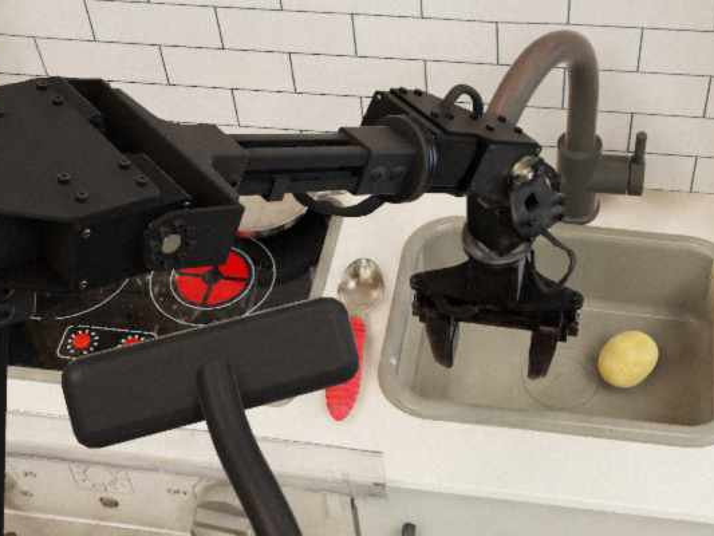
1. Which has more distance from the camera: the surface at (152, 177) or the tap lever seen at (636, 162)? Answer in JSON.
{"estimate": "tap lever seen at (636, 162)"}
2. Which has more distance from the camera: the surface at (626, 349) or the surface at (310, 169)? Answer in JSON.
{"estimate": "surface at (626, 349)"}
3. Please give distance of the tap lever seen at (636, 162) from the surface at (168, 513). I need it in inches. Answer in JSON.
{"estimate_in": 16.4}
